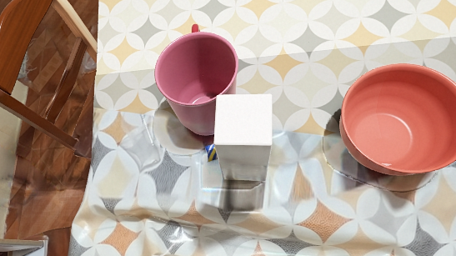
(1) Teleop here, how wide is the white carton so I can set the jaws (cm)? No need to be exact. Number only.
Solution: 7
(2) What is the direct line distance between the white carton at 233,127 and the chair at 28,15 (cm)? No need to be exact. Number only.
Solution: 64
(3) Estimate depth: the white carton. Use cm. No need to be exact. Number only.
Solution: 40
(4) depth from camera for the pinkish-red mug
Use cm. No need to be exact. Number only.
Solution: 59
